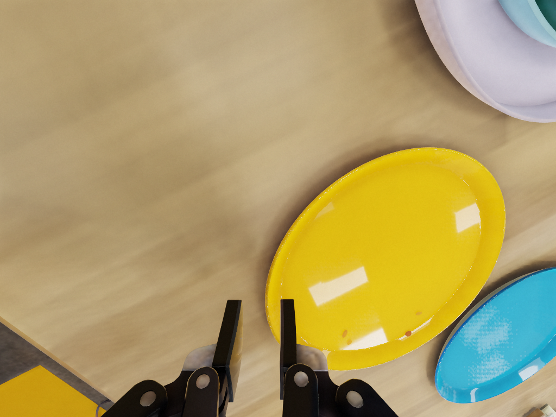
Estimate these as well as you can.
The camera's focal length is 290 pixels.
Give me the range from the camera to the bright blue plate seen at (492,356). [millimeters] The camera is 297 mm from the bright blue plate seen at (492,356).
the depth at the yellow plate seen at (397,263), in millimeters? I'd say 200 mm.
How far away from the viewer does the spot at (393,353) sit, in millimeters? Approximately 236 mm.
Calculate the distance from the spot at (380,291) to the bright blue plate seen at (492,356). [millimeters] About 196 mm.
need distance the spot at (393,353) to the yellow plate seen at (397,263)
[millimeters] Roughly 90 mm in a straight line.
